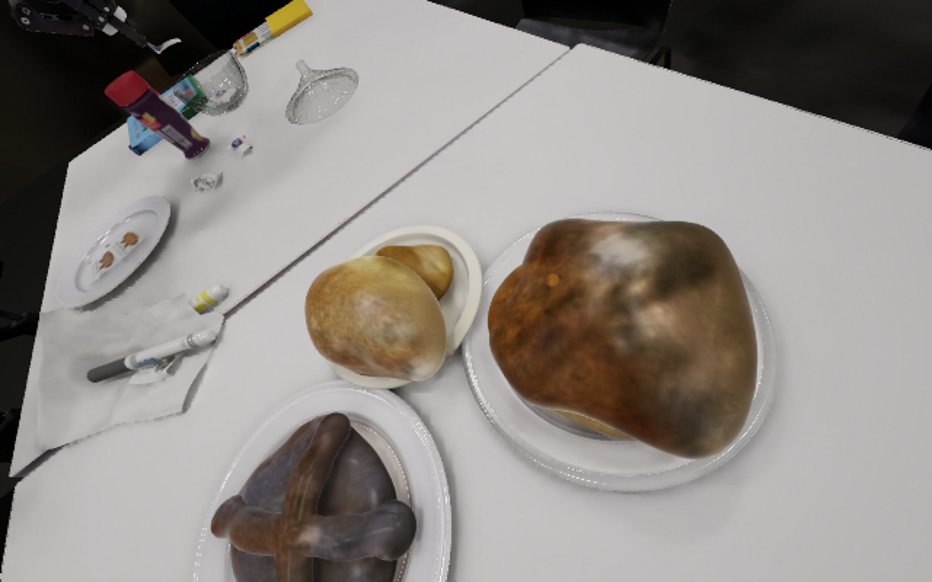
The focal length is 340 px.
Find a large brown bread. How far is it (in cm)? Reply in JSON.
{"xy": [584, 315], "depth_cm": 14.7}
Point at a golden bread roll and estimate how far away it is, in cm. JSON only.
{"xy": [379, 306], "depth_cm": 20.8}
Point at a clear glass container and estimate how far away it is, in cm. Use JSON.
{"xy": [325, 88], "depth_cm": 49.1}
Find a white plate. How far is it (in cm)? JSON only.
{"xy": [149, 220], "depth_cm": 51.0}
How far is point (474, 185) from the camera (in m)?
0.340
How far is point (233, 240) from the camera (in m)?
0.421
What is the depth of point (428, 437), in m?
0.225
